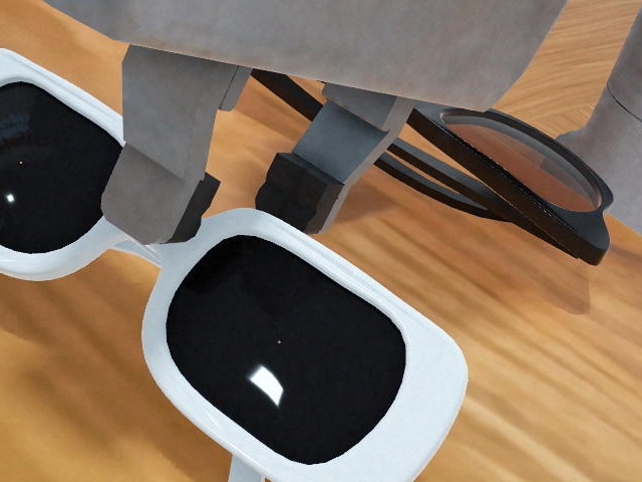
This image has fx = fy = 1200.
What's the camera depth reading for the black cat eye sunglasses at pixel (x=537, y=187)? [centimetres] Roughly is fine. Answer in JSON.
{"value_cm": 38}

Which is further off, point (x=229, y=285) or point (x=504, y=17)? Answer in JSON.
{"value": "point (x=504, y=17)"}

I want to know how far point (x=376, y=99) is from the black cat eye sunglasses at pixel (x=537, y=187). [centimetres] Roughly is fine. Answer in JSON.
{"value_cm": 8}

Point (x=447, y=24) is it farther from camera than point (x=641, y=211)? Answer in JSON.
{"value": false}

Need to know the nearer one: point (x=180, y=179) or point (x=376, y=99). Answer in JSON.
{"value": "point (x=180, y=179)"}

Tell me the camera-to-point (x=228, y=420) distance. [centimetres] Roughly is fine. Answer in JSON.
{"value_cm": 26}

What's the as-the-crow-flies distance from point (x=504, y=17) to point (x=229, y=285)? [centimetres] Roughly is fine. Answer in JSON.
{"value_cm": 12}

